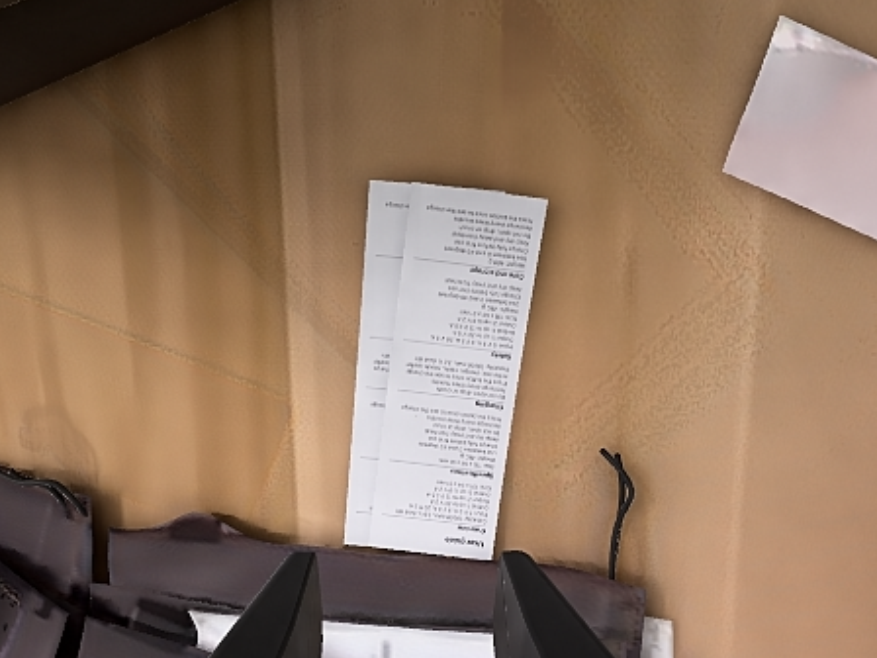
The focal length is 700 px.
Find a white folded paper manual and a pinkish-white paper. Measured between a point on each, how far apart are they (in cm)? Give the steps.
White folded paper manual: at (464, 341), depth: about 25.7 cm
Pinkish-white paper: at (854, 110), depth: about 24.0 cm
Offset across the image: about 15.3 cm
Depth offset = 25.7 - 24.0 = 1.7 cm
Total distance = sqrt(offset across the image^2 + depth offset^2) = sqrt(15.3^2 + 1.7^2) = 15.4 cm
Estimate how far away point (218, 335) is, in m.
0.260
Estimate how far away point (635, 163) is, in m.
0.248
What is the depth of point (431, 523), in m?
0.268
